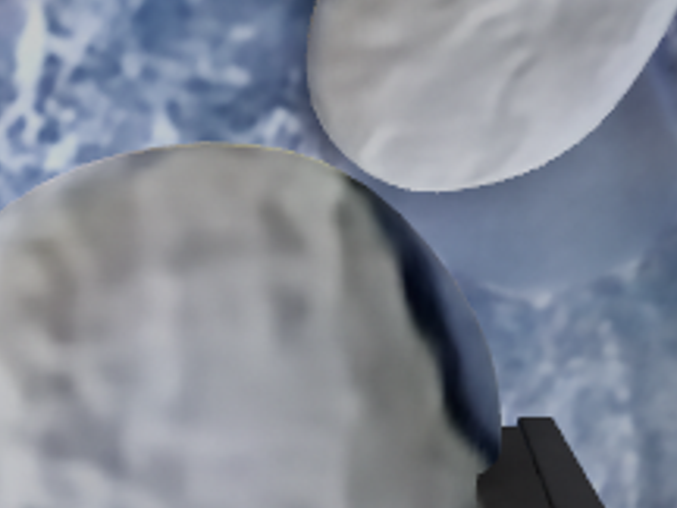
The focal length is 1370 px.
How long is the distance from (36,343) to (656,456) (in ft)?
0.93

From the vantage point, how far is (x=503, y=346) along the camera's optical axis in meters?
0.37

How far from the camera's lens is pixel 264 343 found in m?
0.16

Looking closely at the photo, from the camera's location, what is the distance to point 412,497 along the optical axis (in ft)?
0.55

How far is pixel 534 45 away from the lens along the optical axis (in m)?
0.30

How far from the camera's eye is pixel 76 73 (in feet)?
1.01

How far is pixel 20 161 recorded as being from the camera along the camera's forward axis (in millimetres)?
315

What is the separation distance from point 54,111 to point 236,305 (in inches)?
6.68

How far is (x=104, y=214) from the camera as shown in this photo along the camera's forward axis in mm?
153

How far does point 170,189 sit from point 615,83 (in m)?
0.19

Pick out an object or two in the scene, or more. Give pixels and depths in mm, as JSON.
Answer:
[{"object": "white dough", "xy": [242, 453], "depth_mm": 160}]

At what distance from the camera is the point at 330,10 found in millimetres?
297

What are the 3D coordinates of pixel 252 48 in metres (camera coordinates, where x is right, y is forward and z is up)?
(-0.020, 0.314, 0.047)

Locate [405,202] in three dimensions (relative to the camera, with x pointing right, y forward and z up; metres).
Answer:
(0.016, 0.344, 0.013)
